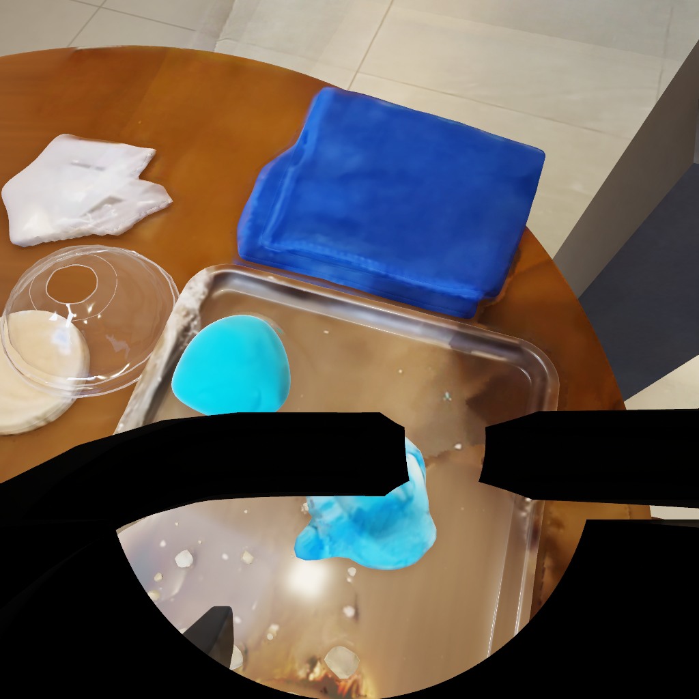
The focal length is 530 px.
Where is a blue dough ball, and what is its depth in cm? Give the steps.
Position in the image: (243, 364)
Edge pixels: (176, 367), (288, 362)
Apparent size = √((288 − 176)² + (367 − 362)²) = 112 px
Actual size ≈ 5.2 cm
Distance = focal length × actual size / apparent size = 530 × 5.2 / 112 = 24.6 cm
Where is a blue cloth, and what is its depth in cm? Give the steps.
Position in the image: (433, 248)
Edge pixels: (264, 165), (520, 240)
Apparent size = √((520 − 264)² + (240 − 165)²) = 267 px
Actual size ≈ 16.3 cm
Distance = focal length × actual size / apparent size = 530 × 16.3 / 267 = 32.4 cm
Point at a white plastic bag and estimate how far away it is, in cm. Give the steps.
Position in the image: (61, 183)
Edge pixels: (2, 195), (139, 178)
Apparent size = √((139 − 2)² + (195 − 178)²) = 138 px
Actual size ≈ 8.1 cm
Distance = focal length × actual size / apparent size = 530 × 8.1 / 138 = 31.1 cm
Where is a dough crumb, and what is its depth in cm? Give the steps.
Position in the image: (345, 665)
Edge pixels: (331, 649), (354, 672)
Apparent size = √((354 − 331)² + (672 − 649)²) = 33 px
Actual size ≈ 1.3 cm
Distance = focal length × actual size / apparent size = 530 × 1.3 / 33 = 20.9 cm
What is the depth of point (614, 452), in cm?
1.7
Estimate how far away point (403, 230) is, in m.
0.305
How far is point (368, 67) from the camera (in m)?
1.471
